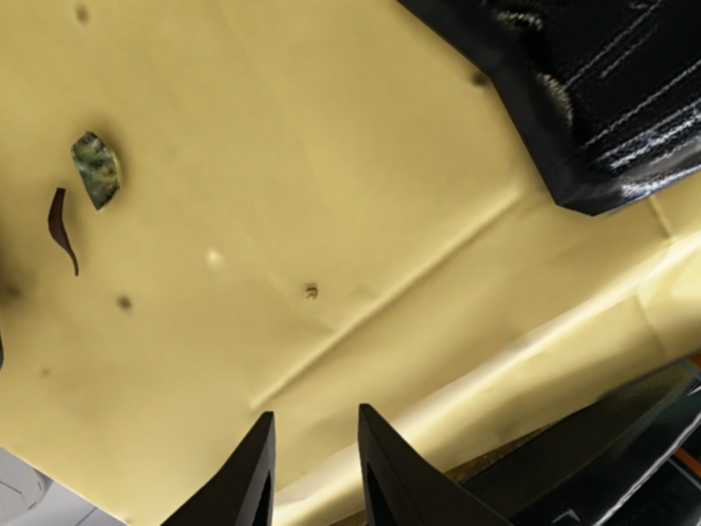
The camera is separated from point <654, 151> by 120 millimeters.
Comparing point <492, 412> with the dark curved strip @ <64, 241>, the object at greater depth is point <492, 412>.
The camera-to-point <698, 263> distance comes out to 194 millimeters.
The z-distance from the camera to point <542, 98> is 115 millimeters.
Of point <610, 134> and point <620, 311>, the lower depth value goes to point <610, 134>.
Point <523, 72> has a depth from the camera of 112 millimeters.
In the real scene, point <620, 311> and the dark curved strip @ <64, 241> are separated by 251 millimeters, point to point.
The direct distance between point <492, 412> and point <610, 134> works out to 153 millimeters.
